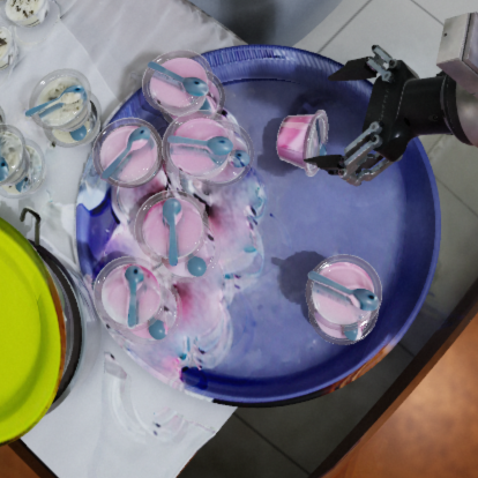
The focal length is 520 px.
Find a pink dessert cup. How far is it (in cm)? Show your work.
Position in the image: (298, 132)
Endpoints: (302, 115), (302, 168)
Size in the image = 168 - 115 = 53 px
Actual size ≈ 6.2 cm
Depth = focal length · actual size / size in the image = 520 · 6.2 / 53 = 60.8 cm
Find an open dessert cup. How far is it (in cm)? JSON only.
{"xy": [24, 10], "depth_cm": 63.8}
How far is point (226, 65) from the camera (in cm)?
64.3
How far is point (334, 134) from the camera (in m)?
0.641
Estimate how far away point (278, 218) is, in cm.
63.3
